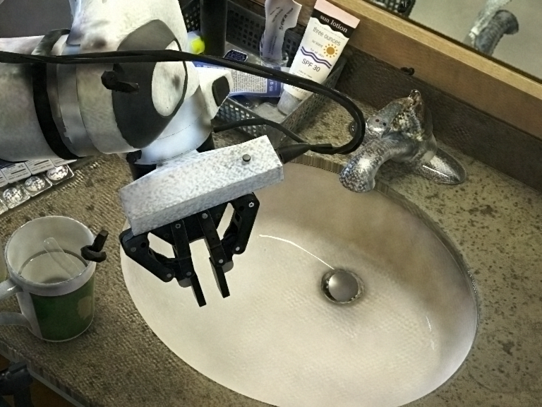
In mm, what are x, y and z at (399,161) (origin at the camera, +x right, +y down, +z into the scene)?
(155, -51, 1403)

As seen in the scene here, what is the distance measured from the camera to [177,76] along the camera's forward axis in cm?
90.3

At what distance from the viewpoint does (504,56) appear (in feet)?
4.372

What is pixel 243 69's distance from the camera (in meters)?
0.825

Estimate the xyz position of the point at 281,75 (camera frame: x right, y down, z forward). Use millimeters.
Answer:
(7, -92, 834)

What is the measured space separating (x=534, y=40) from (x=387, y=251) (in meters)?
0.334

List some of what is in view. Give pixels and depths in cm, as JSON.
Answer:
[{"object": "faucet", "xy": [404, 113], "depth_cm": 136.6}, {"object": "white tube", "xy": [327, 37], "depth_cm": 142.5}]

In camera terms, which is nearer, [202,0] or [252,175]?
[252,175]

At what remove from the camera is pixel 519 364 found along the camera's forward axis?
4.047 ft

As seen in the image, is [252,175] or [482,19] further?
[482,19]

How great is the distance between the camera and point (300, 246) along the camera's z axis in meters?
1.515

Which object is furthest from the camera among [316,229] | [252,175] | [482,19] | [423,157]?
[316,229]

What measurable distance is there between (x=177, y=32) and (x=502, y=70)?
52.3 cm

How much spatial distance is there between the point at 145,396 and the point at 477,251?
1.381 feet

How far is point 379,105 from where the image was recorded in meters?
1.484

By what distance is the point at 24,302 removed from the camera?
1182mm

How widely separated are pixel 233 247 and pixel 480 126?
447 mm

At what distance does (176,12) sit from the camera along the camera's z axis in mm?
943
